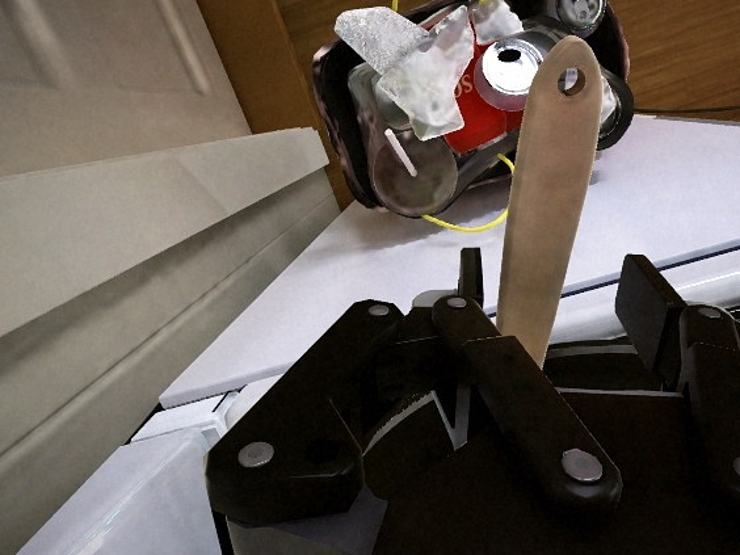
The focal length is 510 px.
Find: distance between gripper tips and the surface at (597, 335).
[a] 58 mm
[b] 86 mm
[c] 127 mm
[d] 187 mm
Answer: [c]
how far do I still have to push forward to be even with the used tissue at (436, 72)
[a] 133 mm
[b] 28 mm
[c] 289 mm
[d] 62 mm
Answer: [c]
What vertical correction in the tool frame aligns the tool tip with the used tissue at (436, 72)?
[a] down 44 mm
[b] up 44 mm
Answer: [b]
